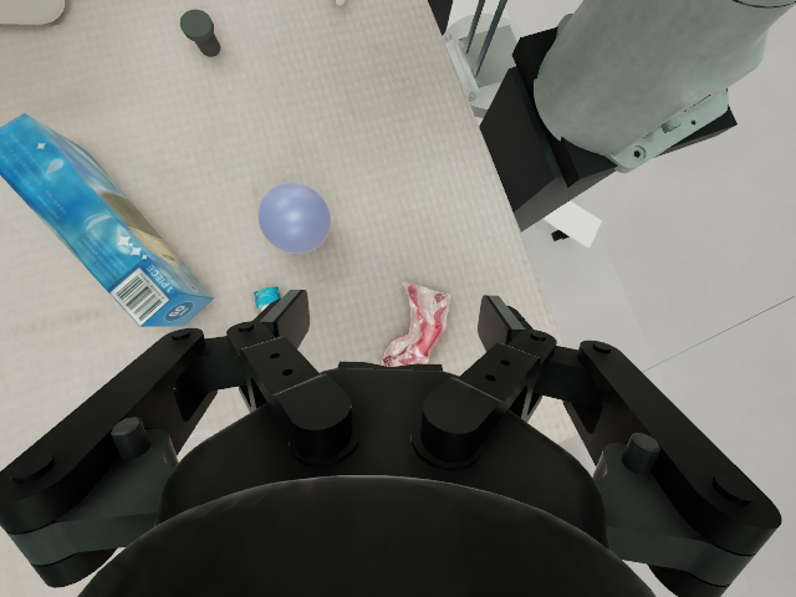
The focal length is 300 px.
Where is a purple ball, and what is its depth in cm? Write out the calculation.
Pixel: (294, 219)
Opposite edges: (270, 242), (318, 194)
Size in the image = sqrt((318 - 270)^2 + (242 - 194)^2) = 68 px
Physical size ≈ 6.0 cm
Depth = focal length * physical size / size in the image = 300 * 6.0 / 68 = 26.5 cm
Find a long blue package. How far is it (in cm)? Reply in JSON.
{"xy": [92, 208], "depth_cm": 24.4}
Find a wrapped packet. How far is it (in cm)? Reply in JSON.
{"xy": [414, 350], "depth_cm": 28.9}
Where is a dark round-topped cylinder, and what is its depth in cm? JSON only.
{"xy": [200, 34], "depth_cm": 29.1}
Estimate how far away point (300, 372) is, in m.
0.073
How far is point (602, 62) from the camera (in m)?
0.256
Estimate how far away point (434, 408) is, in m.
0.060
